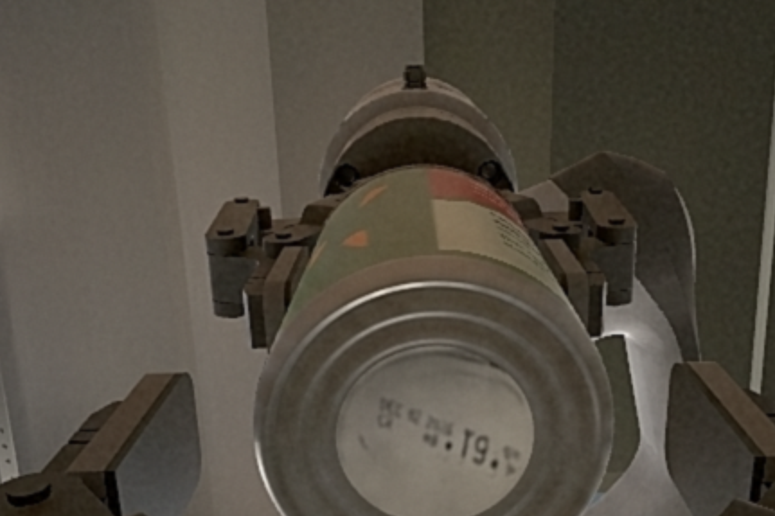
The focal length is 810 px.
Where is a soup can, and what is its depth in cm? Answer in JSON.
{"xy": [418, 466], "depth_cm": 14.5}
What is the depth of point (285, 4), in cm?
186.2
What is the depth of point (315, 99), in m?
1.93
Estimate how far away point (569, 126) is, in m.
2.01
